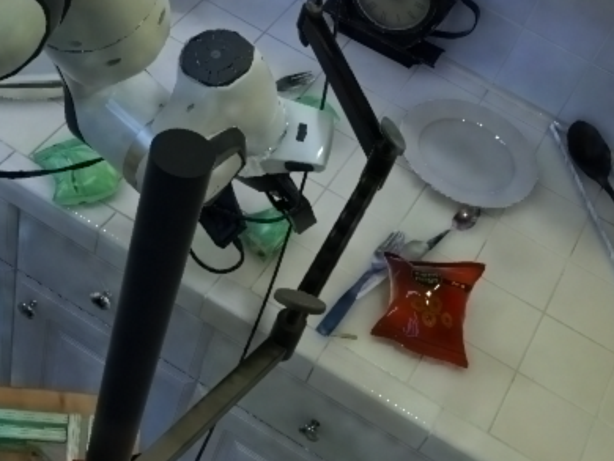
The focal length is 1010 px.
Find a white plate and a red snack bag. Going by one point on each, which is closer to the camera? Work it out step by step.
White plate: at (449, 129), depth ≈ 150.3 cm
Red snack bag: at (425, 291), depth ≈ 121.7 cm
Depths: 121.7 < 150.3
Closer to the camera: red snack bag
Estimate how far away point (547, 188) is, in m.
1.489
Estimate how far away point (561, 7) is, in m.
1.458
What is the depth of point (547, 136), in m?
1.560
